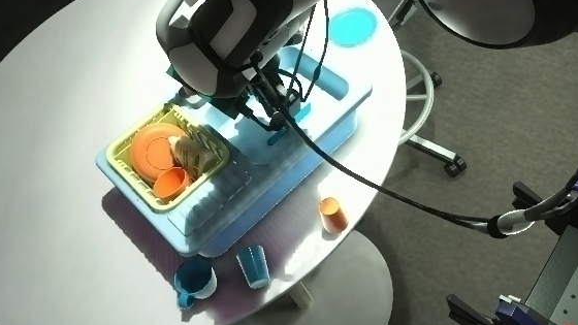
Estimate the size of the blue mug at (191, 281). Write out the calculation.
Actual size ≈ 5.9 cm
Opposite edges: (178, 290), (212, 269)
Apparent size = sqrt((212 - 178)^2 + (290 - 269)^2) = 40 px
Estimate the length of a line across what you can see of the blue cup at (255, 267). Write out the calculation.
Actual size ≈ 6.2 cm
Opposite edges: (247, 247), (263, 286)
Apparent size = sqrt((263 - 247)^2 + (286 - 247)^2) = 42 px
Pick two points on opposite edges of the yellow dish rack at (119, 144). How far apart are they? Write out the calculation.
Actual size ≈ 14.1 cm
Opposite edges: (133, 187), (200, 123)
Apparent size = sqrt((200 - 133)^2 + (187 - 123)^2) = 93 px
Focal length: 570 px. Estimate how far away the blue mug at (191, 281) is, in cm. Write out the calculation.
Distance from the camera = focal length * actual size / apparent size = 570 * 5.9 / 40 = 84.1 cm
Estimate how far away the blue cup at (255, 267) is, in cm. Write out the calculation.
Distance from the camera = focal length * actual size / apparent size = 570 * 6.2 / 42 = 84.1 cm
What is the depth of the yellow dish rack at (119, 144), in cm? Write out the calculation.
Distance from the camera = focal length * actual size / apparent size = 570 * 14.1 / 93 = 86.4 cm
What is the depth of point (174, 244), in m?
0.804
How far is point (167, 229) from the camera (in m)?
0.818
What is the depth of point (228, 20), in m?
0.499
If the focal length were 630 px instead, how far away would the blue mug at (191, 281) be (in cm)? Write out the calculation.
Distance from the camera = focal length * actual size / apparent size = 630 * 5.9 / 40 = 92.9 cm
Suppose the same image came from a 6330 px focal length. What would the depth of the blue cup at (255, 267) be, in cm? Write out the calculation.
Distance from the camera = focal length * actual size / apparent size = 6330 * 6.2 / 42 = 934.4 cm
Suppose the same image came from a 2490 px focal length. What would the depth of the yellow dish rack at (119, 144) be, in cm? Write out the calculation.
Distance from the camera = focal length * actual size / apparent size = 2490 * 14.1 / 93 = 377.5 cm
